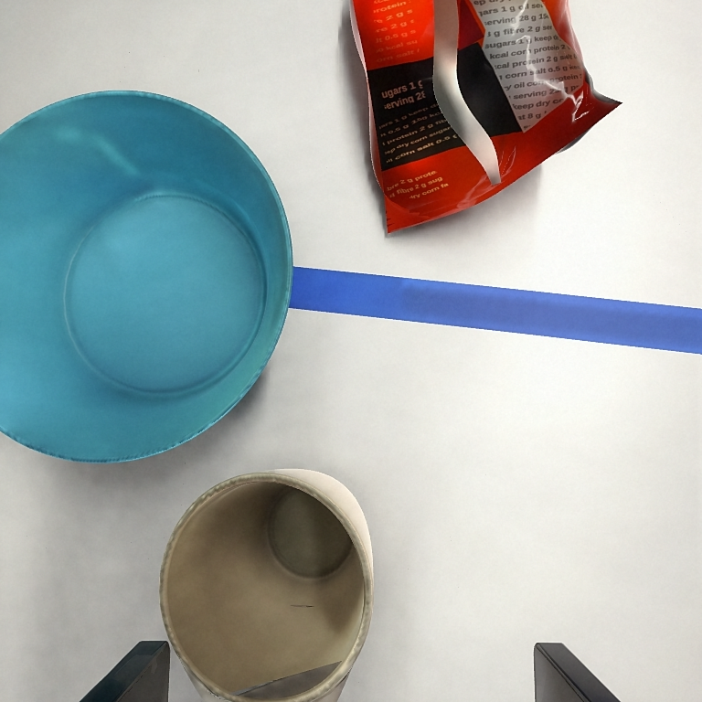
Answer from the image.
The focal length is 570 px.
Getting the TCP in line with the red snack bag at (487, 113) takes 6.3 centimetres right and 20.1 centimetres up.
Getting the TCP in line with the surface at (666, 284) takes 16.6 centimetres right and 13.2 centimetres up.
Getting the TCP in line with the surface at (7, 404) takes 16.2 centimetres left and 6.9 centimetres up.
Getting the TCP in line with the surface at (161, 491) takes 10.6 centimetres left and 2.2 centimetres up.
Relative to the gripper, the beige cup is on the left.
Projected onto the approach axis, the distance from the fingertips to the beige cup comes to 15.5 centimetres.
